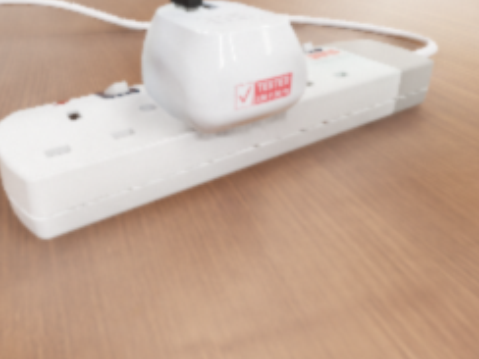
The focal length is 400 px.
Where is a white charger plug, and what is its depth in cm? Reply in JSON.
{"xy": [205, 75], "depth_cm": 12.2}
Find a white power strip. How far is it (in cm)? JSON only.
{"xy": [48, 163], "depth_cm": 12.3}
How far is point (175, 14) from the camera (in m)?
0.144
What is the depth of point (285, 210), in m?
0.142
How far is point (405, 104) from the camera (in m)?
0.205
